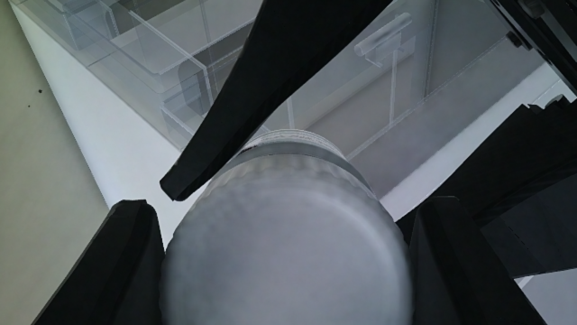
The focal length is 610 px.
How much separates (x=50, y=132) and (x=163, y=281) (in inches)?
12.73

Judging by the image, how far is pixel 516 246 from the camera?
4.25 inches

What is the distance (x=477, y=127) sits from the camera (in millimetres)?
209

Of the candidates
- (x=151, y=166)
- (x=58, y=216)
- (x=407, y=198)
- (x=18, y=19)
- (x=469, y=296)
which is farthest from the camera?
(x=58, y=216)

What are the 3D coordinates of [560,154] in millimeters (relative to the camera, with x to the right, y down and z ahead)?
(45, -1, 101)

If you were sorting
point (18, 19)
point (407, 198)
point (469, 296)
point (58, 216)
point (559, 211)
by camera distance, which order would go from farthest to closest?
point (58, 216) → point (18, 19) → point (407, 198) → point (559, 211) → point (469, 296)

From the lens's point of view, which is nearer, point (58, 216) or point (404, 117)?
point (404, 117)

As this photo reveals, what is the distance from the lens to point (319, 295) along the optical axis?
84mm

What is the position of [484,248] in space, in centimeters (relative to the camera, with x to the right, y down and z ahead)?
(2.4, 1.0, 7.3)

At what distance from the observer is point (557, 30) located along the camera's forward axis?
0.09m

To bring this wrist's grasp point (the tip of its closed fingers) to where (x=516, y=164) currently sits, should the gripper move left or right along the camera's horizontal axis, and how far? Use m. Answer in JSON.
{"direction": "right", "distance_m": 0.043}

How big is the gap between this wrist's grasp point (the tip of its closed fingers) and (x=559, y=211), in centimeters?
4.7

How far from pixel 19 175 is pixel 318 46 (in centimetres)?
32.3

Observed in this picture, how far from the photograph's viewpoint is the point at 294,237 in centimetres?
8.3

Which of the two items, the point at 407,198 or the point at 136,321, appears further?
the point at 407,198

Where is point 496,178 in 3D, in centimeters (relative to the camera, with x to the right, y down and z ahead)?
(3.9, 0.3, 11.6)

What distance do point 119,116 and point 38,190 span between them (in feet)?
0.51

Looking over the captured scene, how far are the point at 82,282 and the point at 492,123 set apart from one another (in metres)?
0.18

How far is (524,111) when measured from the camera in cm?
13.8

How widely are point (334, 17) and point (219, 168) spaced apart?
0.04 m

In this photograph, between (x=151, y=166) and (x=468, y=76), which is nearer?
(x=468, y=76)

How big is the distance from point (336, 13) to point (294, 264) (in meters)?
0.04

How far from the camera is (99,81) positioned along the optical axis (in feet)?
0.87

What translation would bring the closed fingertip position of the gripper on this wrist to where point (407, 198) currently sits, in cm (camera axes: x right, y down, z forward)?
(3.9, 0.0, 10.8)

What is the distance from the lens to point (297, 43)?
10.7 centimetres

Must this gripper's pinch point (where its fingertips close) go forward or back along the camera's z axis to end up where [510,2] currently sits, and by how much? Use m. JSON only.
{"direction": "forward", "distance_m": 0.021}

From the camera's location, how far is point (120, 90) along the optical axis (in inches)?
10.19
